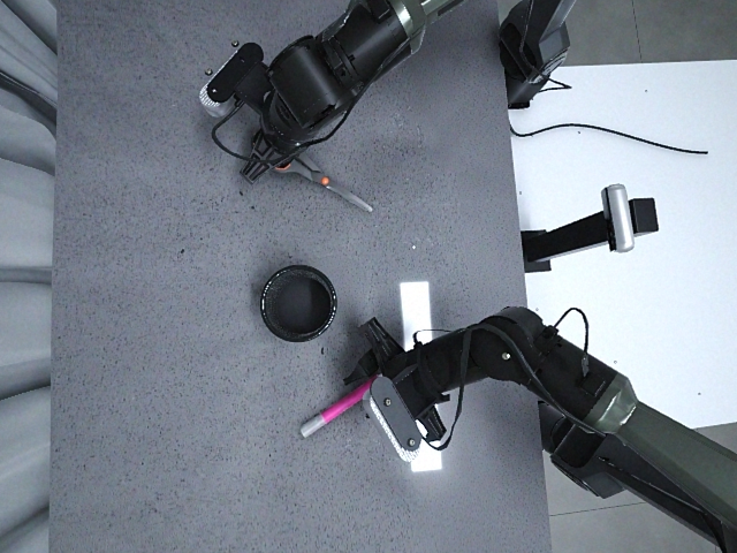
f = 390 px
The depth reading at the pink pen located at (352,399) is 53.1 cm.
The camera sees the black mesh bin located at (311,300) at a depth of 55.0 cm.
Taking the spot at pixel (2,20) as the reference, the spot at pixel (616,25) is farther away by 112.0 cm.
